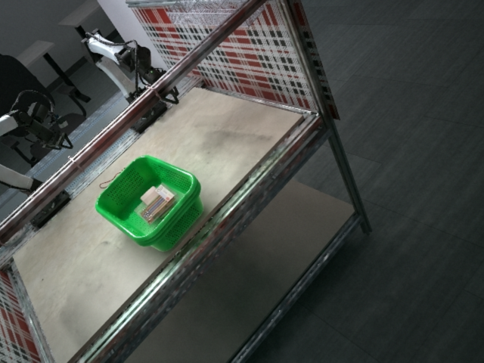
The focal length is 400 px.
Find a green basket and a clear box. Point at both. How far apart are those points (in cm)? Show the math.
Green basket: at (167, 224), depth ≈ 114.8 cm
Clear box: at (160, 193), depth ≈ 133.4 cm
Offset in the image plane ≈ 9.2 cm
Depth offset = 133.4 − 114.8 = 18.6 cm
Distance = √(offset in the image plane² + depth offset²) = √(9.2² + 18.6²) = 20.8 cm
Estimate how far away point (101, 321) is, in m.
1.17
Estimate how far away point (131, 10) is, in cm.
193.3
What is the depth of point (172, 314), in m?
1.81
